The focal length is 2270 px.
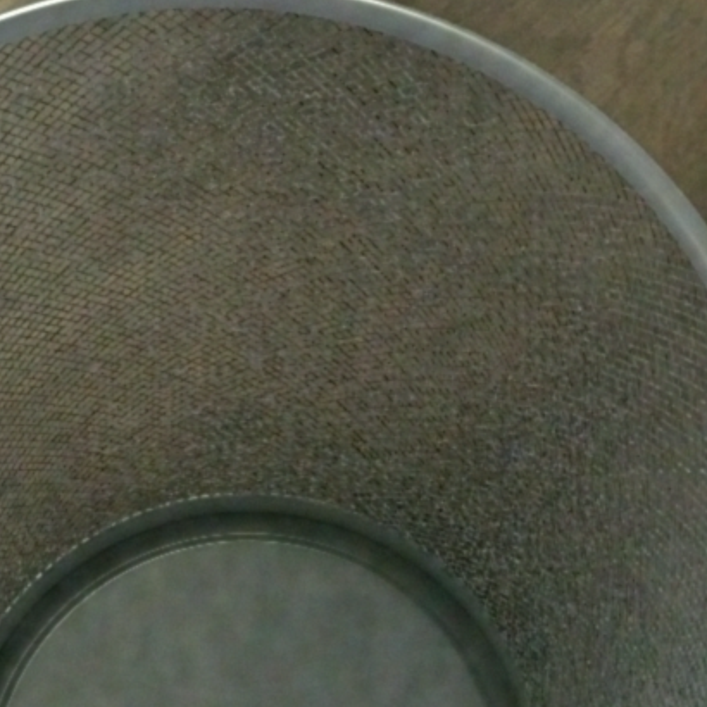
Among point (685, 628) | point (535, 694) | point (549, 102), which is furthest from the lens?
point (535, 694)

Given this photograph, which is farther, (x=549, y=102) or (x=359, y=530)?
(x=359, y=530)

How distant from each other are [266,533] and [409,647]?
0.059 metres

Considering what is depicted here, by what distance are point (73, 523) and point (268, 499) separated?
0.207 ft

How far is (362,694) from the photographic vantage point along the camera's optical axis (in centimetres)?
70.0

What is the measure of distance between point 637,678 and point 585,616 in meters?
0.050

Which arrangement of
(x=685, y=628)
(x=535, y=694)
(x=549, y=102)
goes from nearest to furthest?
(x=549, y=102)
(x=685, y=628)
(x=535, y=694)

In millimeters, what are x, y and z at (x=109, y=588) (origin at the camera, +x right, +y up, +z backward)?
(-77, -74, -713)

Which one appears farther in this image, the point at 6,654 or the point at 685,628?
the point at 6,654

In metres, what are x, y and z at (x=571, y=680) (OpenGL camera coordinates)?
(0.062, -0.092, -0.640)

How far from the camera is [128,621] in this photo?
70.8 centimetres

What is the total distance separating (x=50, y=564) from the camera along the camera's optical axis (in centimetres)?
70.6

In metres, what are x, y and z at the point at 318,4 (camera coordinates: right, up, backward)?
(-0.008, 0.075, -0.490)

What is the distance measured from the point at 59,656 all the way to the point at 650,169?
306 millimetres

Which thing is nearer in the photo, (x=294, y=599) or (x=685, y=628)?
(x=685, y=628)

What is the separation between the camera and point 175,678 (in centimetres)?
70.2

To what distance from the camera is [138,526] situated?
71.8cm

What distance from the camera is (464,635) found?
71.0 centimetres

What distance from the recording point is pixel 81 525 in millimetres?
698

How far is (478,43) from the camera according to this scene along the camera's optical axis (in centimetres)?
48.6

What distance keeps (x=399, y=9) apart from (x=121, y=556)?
28.1 cm

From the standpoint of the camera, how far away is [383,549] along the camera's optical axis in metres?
0.721

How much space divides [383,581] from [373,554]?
0.010 meters
